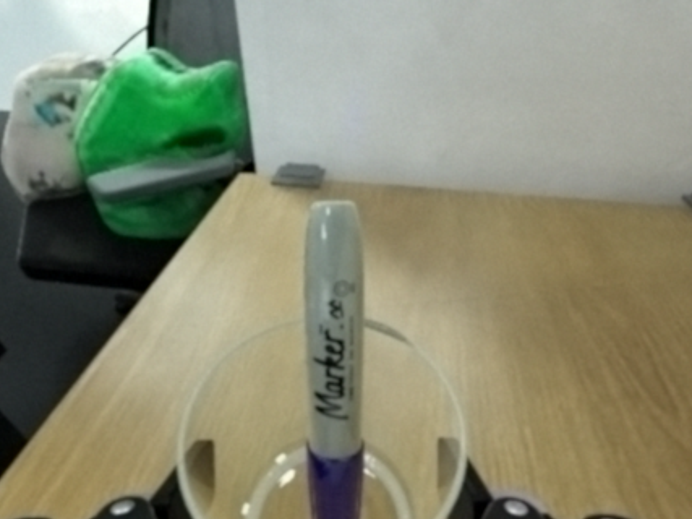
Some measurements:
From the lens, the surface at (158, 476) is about 24.2 cm away.
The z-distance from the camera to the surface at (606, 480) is 24.7 cm.
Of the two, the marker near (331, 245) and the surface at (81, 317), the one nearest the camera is the marker near (331, 245).
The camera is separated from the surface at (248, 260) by 42.1 cm.
